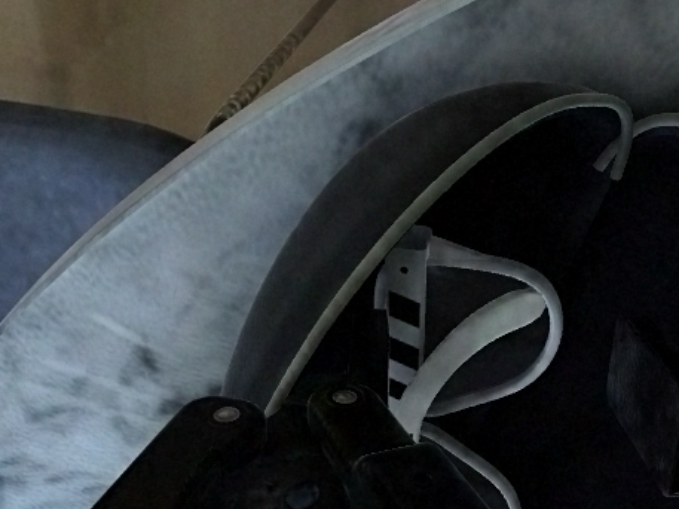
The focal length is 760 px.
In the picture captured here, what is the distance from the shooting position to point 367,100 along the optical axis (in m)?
0.162

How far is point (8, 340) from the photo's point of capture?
0.712 ft

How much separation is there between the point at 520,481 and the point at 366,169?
13.1cm

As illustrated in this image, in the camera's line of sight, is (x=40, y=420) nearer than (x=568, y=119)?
No

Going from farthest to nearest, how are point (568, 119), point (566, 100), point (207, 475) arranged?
point (568, 119) → point (566, 100) → point (207, 475)

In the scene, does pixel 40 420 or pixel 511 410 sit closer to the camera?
pixel 511 410

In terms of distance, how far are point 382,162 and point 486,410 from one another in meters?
0.095

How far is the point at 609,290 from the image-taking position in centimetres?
17.6

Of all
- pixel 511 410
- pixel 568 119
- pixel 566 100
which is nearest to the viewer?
pixel 566 100

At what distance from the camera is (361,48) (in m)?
0.161

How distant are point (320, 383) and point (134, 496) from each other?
0.046 m

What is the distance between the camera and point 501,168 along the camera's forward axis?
0.164 meters

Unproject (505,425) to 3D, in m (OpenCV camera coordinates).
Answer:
(0.045, 0.047, 0.205)

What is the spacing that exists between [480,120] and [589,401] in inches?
4.20

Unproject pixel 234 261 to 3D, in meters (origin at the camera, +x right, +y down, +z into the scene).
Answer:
(-0.026, 0.002, 0.191)

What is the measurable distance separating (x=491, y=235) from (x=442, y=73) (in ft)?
0.129

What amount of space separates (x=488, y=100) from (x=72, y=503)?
0.205m

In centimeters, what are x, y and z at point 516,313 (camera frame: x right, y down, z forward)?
(3.7, 1.2, 15.7)

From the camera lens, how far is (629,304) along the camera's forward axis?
17.9cm

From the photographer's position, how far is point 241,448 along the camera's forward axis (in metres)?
0.111

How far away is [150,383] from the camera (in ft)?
0.720

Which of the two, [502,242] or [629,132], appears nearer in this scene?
[629,132]

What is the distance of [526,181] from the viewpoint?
0.164m
